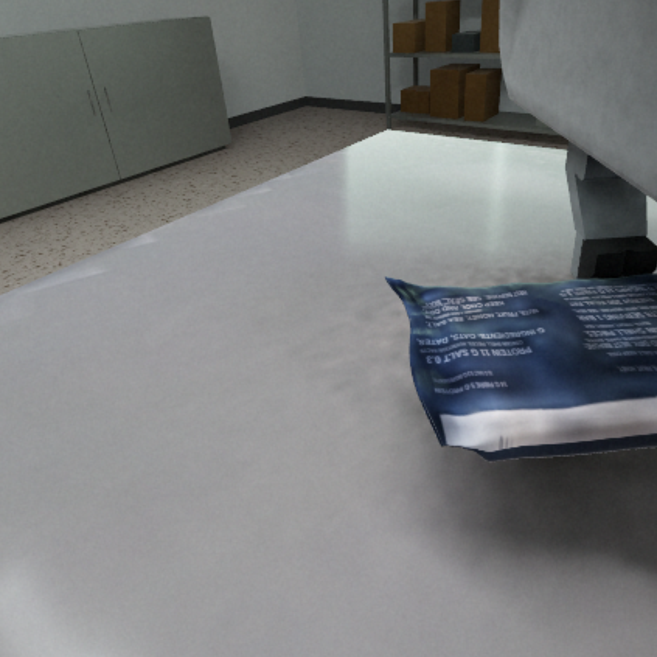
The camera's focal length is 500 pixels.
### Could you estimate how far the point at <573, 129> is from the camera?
~0.121 metres

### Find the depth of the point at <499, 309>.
~0.134 metres

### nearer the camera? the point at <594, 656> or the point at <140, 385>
the point at <594, 656>

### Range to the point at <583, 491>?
~0.144 metres

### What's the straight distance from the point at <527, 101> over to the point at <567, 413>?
~0.104 metres

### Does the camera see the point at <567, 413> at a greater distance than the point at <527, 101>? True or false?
false

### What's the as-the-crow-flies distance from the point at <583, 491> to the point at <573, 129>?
~0.098 metres

